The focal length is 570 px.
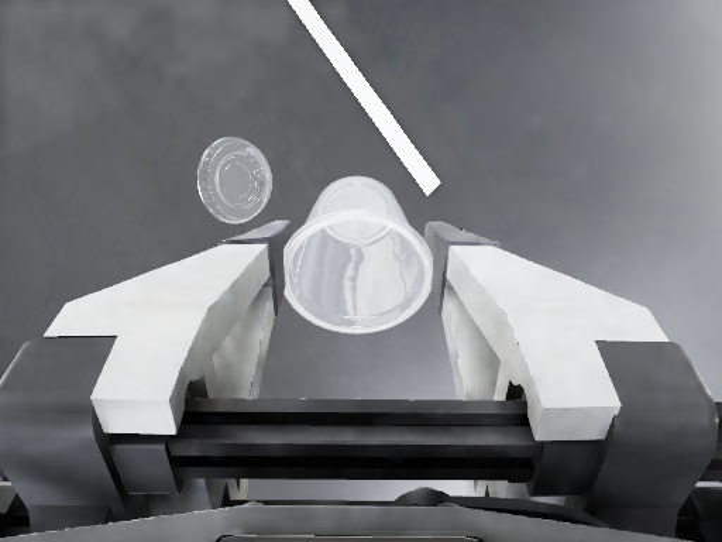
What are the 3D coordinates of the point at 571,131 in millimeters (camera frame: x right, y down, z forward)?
(91, -60, 245)

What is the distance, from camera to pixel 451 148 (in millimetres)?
268

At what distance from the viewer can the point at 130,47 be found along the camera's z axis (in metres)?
0.336

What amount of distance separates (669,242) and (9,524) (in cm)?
24.2

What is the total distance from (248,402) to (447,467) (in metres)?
0.033

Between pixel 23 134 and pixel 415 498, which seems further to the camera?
pixel 23 134

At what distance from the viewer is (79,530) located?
6.3cm

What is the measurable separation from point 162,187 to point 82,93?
3.31 inches

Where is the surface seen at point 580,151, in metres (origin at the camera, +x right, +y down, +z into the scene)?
(0.095, -0.052, 0.245)

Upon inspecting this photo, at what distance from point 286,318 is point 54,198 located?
0.192 meters

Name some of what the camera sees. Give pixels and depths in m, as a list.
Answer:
- clear plastic cup (371, 254): 0.190 m
- cup lid (223, 181): 0.318 m

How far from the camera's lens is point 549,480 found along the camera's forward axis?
0.292ft

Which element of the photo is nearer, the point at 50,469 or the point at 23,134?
the point at 50,469

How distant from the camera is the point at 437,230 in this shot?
0.152 metres

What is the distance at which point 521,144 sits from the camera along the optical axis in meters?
0.255

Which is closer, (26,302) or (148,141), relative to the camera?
(148,141)

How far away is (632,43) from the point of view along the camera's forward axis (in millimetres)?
231

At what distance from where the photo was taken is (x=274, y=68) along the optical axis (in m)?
0.299
